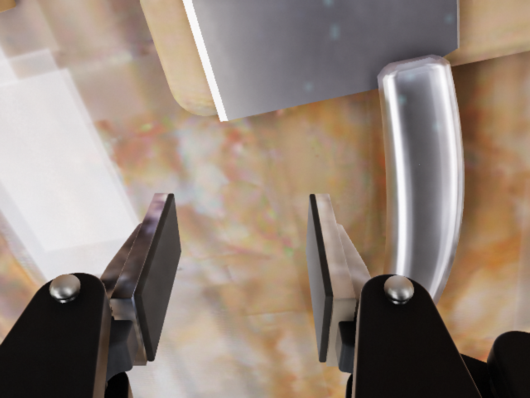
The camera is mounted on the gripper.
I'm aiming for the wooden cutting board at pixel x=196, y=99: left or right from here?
left
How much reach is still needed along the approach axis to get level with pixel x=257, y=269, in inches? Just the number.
3.1
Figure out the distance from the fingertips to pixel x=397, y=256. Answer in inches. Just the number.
3.4
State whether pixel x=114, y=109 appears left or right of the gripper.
left
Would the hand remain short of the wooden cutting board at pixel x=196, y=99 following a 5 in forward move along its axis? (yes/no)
no
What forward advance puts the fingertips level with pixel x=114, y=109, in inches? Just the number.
3.2
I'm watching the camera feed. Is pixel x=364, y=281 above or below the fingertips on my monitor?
below
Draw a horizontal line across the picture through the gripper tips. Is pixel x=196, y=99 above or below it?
above
